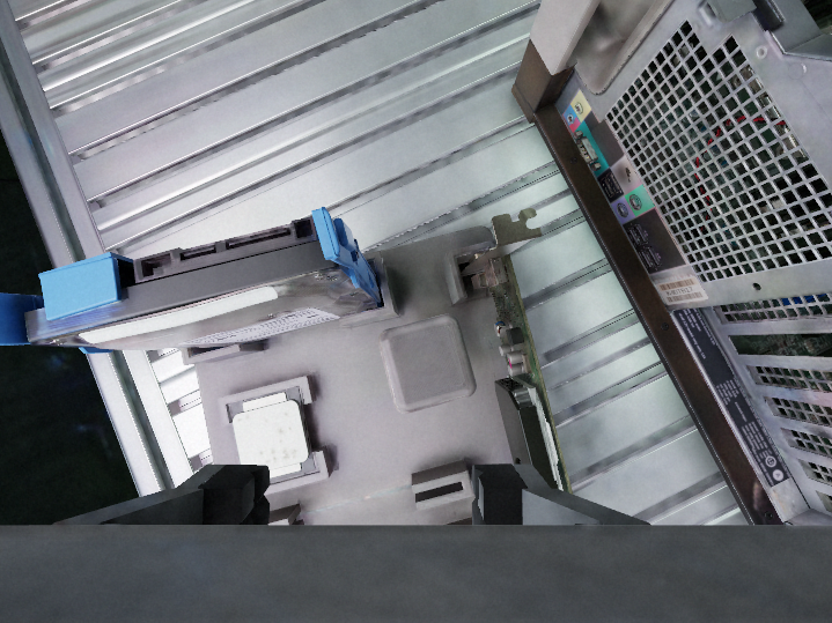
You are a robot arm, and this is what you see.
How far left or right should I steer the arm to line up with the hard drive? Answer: 64mm to the left.
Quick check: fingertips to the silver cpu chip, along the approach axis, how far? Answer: Something like 157mm.
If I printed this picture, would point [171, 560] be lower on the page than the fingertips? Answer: Yes.
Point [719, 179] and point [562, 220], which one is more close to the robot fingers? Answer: Closer one's point [562, 220].
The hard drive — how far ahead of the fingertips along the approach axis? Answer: 27mm or so.
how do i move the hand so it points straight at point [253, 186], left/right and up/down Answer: Correction is 108mm to the left and 139mm up.
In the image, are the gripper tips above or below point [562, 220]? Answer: In the image, the gripper tips are below point [562, 220].
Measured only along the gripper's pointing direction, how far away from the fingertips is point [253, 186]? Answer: Around 203mm forward.
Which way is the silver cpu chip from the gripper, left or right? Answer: Confirmed: left.
